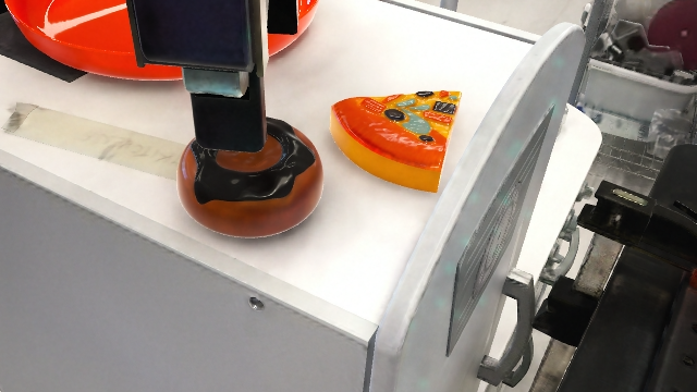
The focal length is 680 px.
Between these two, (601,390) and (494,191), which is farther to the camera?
(601,390)

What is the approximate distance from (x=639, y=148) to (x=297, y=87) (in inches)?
61.99

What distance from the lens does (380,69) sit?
1.247 feet

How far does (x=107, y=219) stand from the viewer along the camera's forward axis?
0.916ft

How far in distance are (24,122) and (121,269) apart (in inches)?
3.63

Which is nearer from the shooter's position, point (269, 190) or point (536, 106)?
point (269, 190)

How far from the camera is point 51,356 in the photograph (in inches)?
15.92

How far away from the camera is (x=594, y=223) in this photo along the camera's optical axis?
0.42 metres

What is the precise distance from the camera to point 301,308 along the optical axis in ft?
0.81

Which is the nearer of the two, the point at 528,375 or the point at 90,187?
the point at 90,187

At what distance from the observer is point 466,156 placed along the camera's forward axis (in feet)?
0.82

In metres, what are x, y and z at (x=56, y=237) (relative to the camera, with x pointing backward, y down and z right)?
(-0.312, 0.019, -0.133)

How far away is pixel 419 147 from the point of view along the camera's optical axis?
0.30 m

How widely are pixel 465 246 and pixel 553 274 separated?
2.268 feet

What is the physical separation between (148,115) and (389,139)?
0.400 feet

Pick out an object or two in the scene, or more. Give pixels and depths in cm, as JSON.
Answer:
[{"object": "white panel", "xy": [435, 321], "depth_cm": 27.6}, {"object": "brown donut toy", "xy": [292, 188], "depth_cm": 26.7}, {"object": "orange pizza slice toy", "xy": [414, 127], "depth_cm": 31.0}]

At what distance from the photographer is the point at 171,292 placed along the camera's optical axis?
0.943ft

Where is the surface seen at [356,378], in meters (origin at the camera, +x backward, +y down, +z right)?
(-0.254, 0.068, 0.003)
